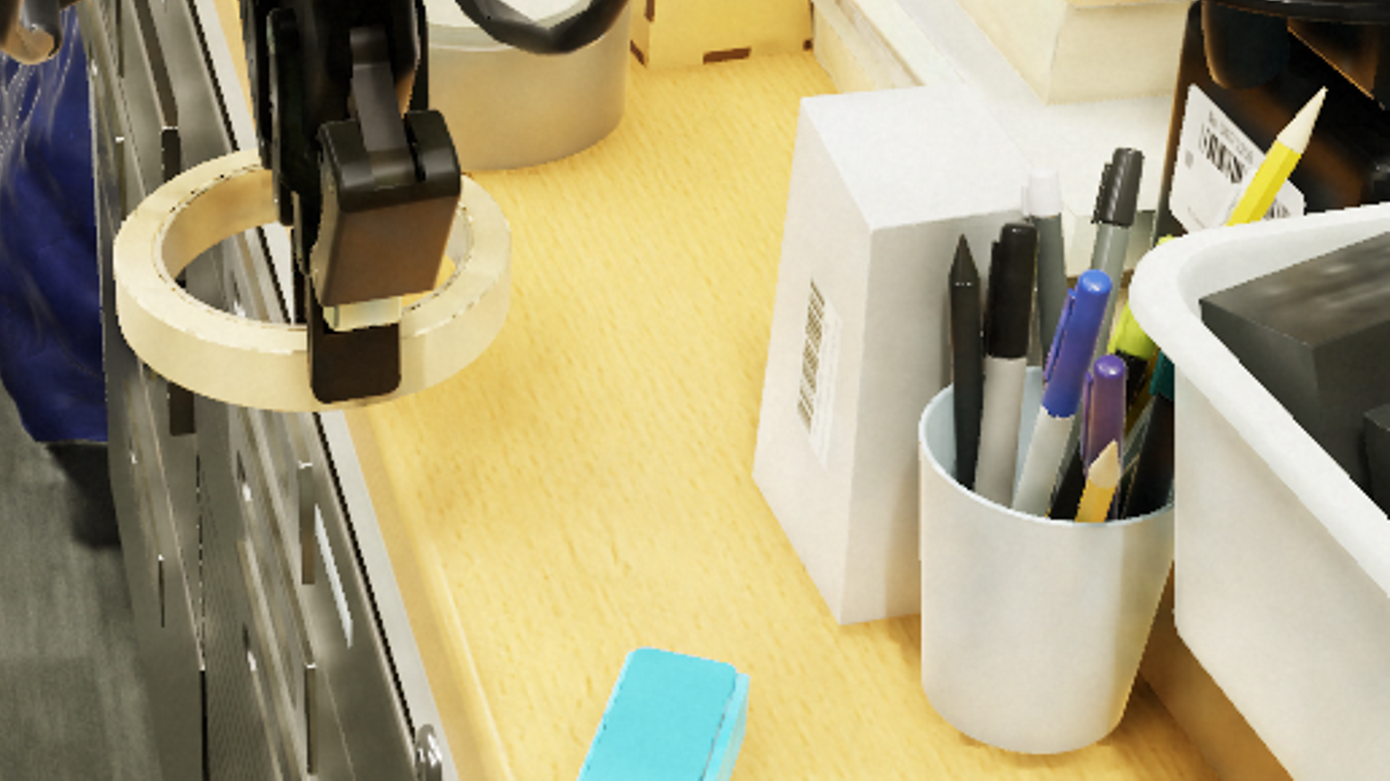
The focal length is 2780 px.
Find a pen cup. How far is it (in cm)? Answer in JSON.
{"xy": [1070, 631], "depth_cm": 68.0}
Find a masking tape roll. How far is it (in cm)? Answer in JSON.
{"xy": [189, 222], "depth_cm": 73.2}
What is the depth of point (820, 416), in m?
0.743
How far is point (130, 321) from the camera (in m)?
0.698
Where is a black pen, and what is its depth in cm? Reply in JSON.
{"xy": [960, 276], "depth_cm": 69.1}
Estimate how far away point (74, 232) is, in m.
2.308
